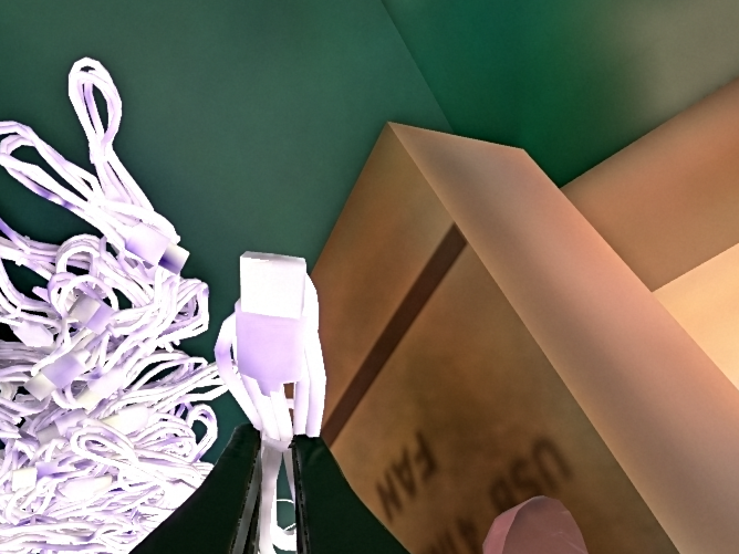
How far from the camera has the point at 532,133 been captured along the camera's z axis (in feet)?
1.24

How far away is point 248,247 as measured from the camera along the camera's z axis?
357 mm

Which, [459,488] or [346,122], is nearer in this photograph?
[459,488]

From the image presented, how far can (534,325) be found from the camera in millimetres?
246

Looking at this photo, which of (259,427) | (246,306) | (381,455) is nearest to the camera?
(246,306)

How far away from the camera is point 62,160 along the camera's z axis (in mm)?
268

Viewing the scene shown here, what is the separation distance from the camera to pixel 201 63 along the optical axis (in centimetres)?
27.5

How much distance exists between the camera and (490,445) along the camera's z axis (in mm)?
252

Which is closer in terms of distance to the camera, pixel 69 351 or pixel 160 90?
pixel 160 90

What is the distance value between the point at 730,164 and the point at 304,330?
1.093 feet

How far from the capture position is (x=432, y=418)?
0.28 meters

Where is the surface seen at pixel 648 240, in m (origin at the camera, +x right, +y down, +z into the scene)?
(0.148, -0.020, 0.377)

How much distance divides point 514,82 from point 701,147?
120 millimetres

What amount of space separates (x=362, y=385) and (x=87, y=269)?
14.6 cm

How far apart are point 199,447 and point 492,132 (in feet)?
0.88

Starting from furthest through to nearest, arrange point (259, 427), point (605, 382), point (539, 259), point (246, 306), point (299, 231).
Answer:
point (299, 231)
point (539, 259)
point (605, 382)
point (259, 427)
point (246, 306)

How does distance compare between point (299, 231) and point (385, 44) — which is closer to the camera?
point (385, 44)

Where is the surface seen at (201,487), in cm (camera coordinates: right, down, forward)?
(-2.9, 3.7, 11.4)

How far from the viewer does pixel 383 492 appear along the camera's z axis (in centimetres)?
30.7

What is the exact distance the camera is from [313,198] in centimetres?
34.9

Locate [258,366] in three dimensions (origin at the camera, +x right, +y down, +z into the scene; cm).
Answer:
(-2.2, 1.7, 12.9)

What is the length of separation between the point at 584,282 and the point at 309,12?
0.16 meters

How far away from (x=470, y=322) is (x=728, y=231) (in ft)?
0.57
